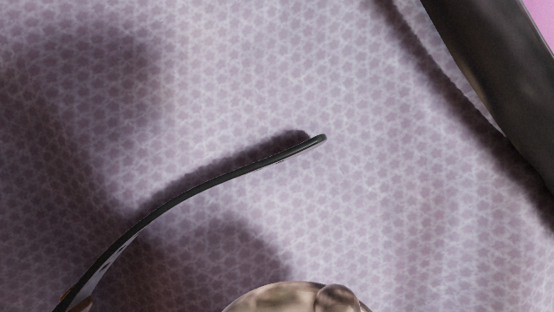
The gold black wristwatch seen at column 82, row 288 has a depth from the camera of 118 mm.
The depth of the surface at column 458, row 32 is 113 mm.
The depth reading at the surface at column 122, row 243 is 117 mm.
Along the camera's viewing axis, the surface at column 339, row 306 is 75 mm out.
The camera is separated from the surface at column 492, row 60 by 108 mm.
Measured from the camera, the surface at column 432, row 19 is 120 mm away.
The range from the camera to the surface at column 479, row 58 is 112 mm.
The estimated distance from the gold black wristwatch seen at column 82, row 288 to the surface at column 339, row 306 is 85 mm.
